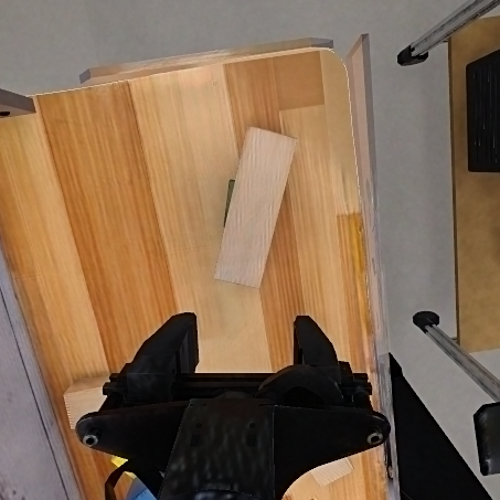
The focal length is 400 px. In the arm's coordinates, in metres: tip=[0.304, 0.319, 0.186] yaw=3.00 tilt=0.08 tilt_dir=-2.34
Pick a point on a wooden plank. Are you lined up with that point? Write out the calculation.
Wooden plank: pixel (244, 233)
Spot straight below the gripper: (247, 281)
Gap right in the image: about 0.000 m
Gap up in the image: about 0.041 m
Image right, in the arm's axes = (cos(yaw), sin(yaw)) = (cos(3.00), sin(3.00)) = (-0.990, 0.141)
Image up, in the arm's axes = (-sin(yaw), cos(yaw)) = (-0.141, -0.990)
Move = gap right * image right + gap up * image up = 0.000 * (-0.990, 0.141) + 0.041 * (-0.141, -0.990) = (-0.006, -0.041) m
New position = tip + move = (0.304, 0.319) + (-0.006, -0.041) = (0.298, 0.278) m
Length of the move = sqrt((-0.006)^2 + (-0.041)^2) = 0.041 m
Lined up (within 0.02 m)? 0.041 >= 0.02, so no
